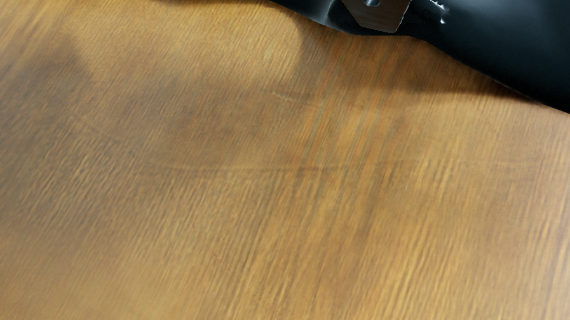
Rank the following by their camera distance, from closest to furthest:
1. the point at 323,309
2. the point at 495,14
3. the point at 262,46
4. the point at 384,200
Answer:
the point at 323,309, the point at 384,200, the point at 495,14, the point at 262,46

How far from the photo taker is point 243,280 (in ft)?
0.986

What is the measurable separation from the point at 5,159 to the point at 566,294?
216 mm

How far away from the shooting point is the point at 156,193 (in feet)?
1.075

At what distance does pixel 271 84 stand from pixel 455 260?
0.106 metres

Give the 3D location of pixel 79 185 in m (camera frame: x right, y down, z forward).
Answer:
(-0.078, 0.010, 0.335)

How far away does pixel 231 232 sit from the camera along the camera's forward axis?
313 mm

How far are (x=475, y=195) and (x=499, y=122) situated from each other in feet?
0.109

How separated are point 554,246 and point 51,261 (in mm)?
175

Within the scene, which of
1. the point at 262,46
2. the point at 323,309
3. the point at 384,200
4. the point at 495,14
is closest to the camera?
the point at 323,309

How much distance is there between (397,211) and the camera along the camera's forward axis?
0.307m

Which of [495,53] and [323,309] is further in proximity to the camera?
[495,53]

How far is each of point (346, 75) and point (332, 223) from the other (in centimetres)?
6.8

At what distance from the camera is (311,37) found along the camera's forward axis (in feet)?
1.189

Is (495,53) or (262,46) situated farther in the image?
(262,46)

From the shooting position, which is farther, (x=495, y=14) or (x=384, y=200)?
(x=495, y=14)

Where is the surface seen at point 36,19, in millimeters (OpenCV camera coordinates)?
(-112, -63, 394)

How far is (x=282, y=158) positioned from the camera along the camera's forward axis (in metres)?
0.328

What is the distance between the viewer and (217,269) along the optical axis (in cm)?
30.5

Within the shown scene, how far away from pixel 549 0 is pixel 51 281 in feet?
0.708

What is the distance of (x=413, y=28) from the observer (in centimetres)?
32.4

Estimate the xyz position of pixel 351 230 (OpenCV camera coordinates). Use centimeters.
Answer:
(2.3, 2.4, 30.6)

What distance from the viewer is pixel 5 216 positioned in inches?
13.07
